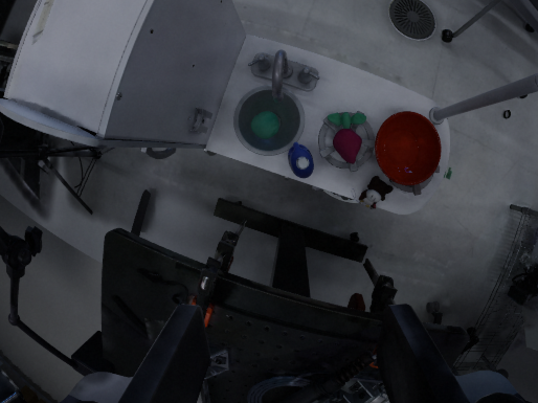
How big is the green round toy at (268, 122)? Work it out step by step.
Real size ~ 6.9 cm
Endpoints: (252, 131), (278, 118)
Size in the image = sqrt((278 - 252)**2 + (131 - 118)**2) = 29 px
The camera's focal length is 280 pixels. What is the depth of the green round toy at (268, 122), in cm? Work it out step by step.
Distance = focal length * real size / size in the image = 280 * 6.9 / 29 = 66.6 cm
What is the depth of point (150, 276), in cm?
34.1
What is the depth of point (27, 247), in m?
0.18
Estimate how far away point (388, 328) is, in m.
0.06
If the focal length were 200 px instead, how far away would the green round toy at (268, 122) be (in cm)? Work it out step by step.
Distance = focal length * real size / size in the image = 200 * 6.9 / 29 = 47.6 cm
